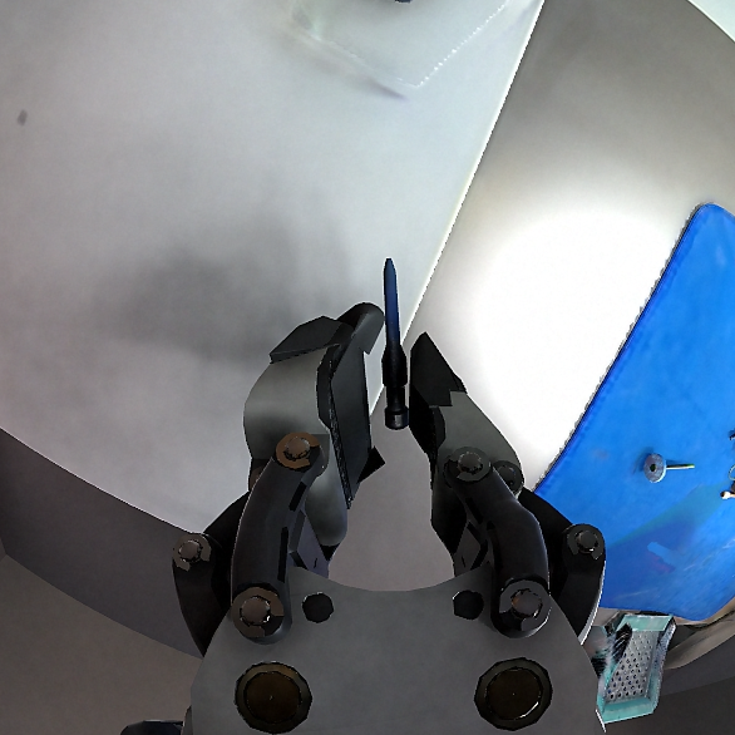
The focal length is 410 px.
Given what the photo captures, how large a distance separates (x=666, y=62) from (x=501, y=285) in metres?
0.135

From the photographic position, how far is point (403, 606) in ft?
0.203

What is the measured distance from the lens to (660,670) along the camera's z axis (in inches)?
8.34

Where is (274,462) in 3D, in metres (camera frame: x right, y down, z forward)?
(-0.018, 0.018, 0.076)

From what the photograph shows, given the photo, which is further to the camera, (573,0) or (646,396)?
(646,396)

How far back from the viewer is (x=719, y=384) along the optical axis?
6.28 inches

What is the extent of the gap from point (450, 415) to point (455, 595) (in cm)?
4.9

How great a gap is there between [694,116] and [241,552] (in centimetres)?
22.6

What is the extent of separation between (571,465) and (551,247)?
10.4 centimetres

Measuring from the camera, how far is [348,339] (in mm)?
95

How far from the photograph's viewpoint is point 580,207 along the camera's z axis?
13.8 centimetres

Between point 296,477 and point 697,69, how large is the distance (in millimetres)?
228

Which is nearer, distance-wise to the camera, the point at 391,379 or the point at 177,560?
the point at 177,560

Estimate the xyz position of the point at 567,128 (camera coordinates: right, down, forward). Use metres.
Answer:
(0.078, -0.092, 0.127)

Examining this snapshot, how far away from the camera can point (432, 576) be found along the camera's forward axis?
8.42 inches

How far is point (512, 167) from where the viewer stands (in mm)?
135

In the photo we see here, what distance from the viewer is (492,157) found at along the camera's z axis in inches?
5.28

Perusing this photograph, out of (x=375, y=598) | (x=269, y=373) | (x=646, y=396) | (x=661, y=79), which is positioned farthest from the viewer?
(x=646, y=396)

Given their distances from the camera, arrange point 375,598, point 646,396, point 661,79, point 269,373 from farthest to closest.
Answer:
point 646,396, point 661,79, point 269,373, point 375,598

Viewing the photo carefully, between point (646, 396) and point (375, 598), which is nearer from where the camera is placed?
point (375, 598)

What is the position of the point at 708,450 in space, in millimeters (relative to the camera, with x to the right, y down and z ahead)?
(195, 50, 175)

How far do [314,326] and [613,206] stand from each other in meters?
0.133

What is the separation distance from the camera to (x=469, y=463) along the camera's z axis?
8.2 centimetres
